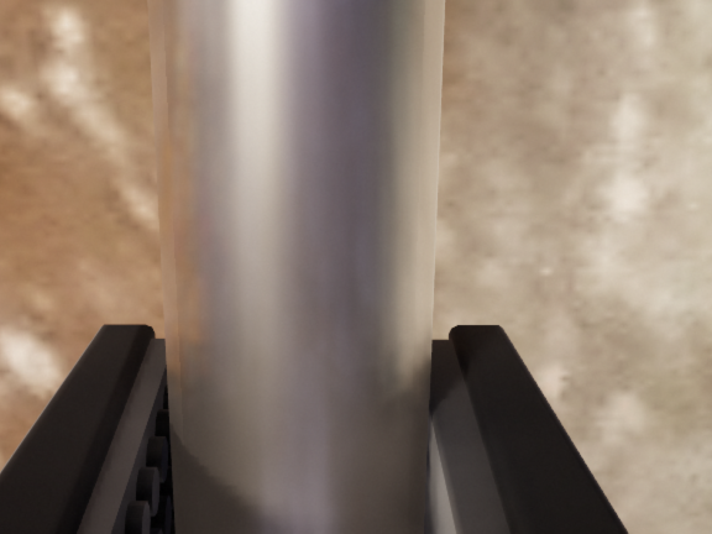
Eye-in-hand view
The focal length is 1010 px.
What is the depth value of point column 132, row 481? Measure in cm. A rough figure will do. Leave out the unit. 6
At what distance from the camera does point column 216, row 423 appear? Measure in cm. A rough figure will do. Leave out the unit. 6
please estimate depth for point column 413, row 213
Measure in cm. A rough figure will do. Leave out the unit. 6
